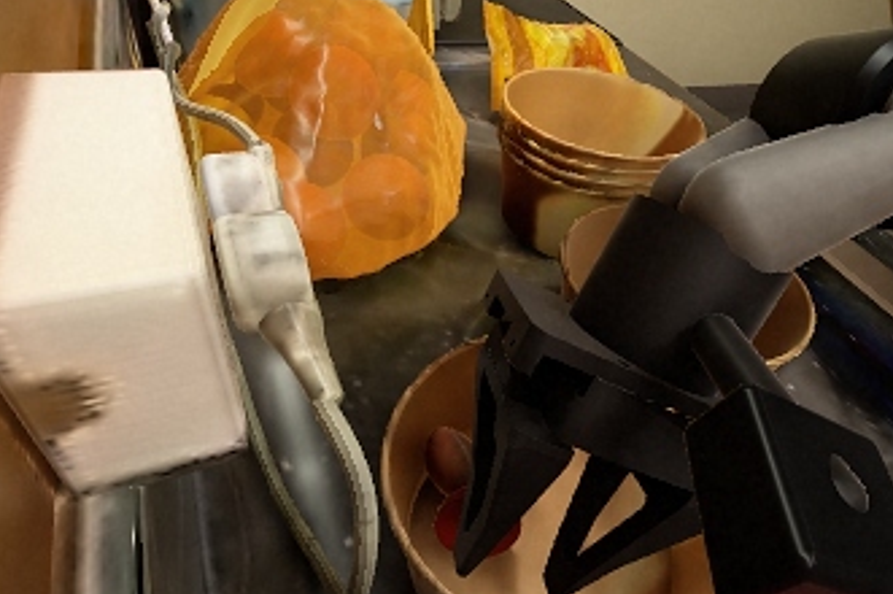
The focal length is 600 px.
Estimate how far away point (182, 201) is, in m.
0.148
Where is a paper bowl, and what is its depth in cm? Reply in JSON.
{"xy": [546, 117], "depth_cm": 47.2}
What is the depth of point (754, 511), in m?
0.110
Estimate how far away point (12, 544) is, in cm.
12.9
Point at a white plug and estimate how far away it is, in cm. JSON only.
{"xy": [284, 290], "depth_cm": 17.0}
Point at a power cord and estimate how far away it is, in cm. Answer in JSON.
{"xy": [349, 460], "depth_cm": 15.5}
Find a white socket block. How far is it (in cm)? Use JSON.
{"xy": [101, 373], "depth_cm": 13.7}
